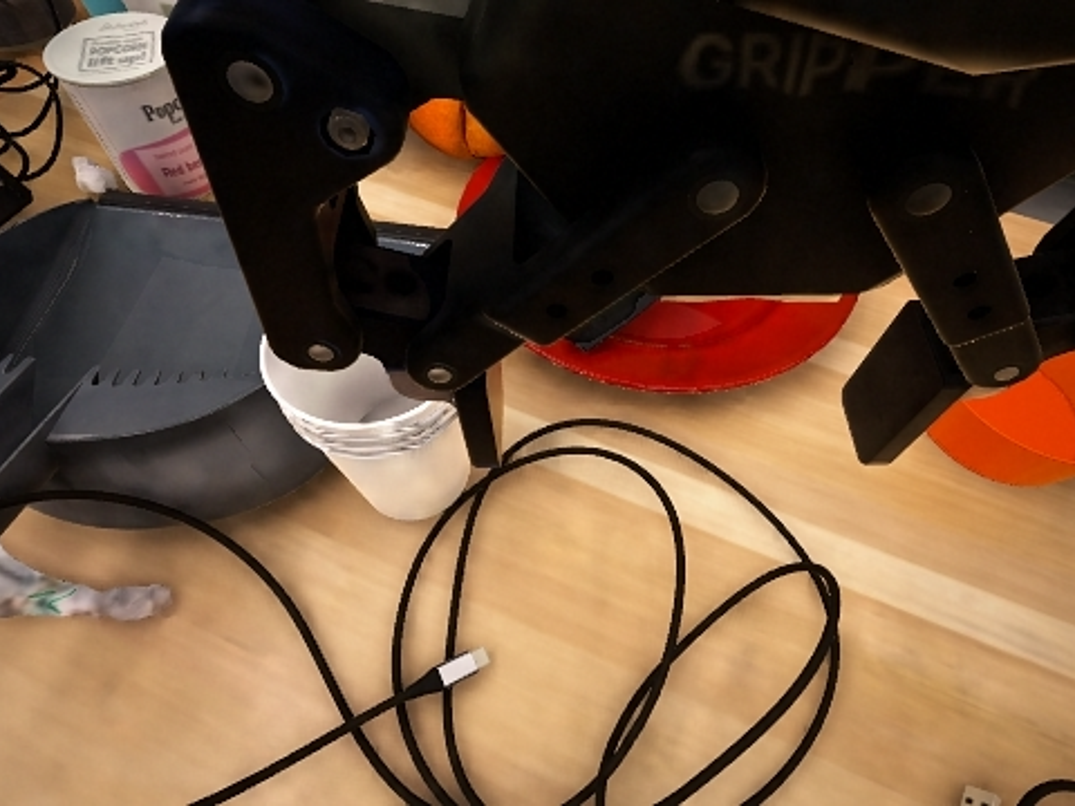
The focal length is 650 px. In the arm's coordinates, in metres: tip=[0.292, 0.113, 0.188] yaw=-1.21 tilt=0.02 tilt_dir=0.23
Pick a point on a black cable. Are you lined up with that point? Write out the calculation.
Black cable: at (460, 672)
Where the gripper would land: (613, 616)
Error right in the picture ≈ -0.069 m
Error up in the picture ≈ -0.025 m
Picture right, in the arm's axes = (cos(yaw), sin(yaw)) = (cos(-1.21), sin(-1.21)) = (0.353, -0.936)
Picture up, in the arm's axes = (-sin(yaw), cos(yaw)) = (0.936, 0.353)
Move = error right * picture right + error up * picture up = -0.069 * (0.353, -0.936) + (-0.025) * (0.936, 0.353) = (-0.048, 0.056) m
Goal = tip + move = (0.292, 0.113) + (-0.048, 0.056) = (0.244, 0.169) m
Length of the move = sqrt((-0.048)^2 + 0.056^2) = 0.074 m
Lined up (within 0.02 m)? 0.074 >= 0.02, so no
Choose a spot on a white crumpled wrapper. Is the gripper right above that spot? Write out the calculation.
White crumpled wrapper: at (48, 596)
Where the gripper would land: (613, 616)
Error right in the picture ≈ -0.257 m
Error up in the picture ≈ 0.013 m
Picture right, in the arm's axes = (cos(yaw), sin(yaw)) = (cos(-1.21), sin(-1.21)) = (0.353, -0.936)
Picture up, in the arm's axes = (-sin(yaw), cos(yaw)) = (0.936, 0.353)
Move = error right * picture right + error up * picture up = -0.257 * (0.353, -0.936) + 0.013 * (0.936, 0.353) = (-0.079, 0.245) m
Goal = tip + move = (0.292, 0.113) + (-0.079, 0.245) = (0.213, 0.358) m
Length of the move = sqrt((-0.079)^2 + 0.245^2) = 0.257 m
Lined up (within 0.02 m)? 0.257 >= 0.02, so no
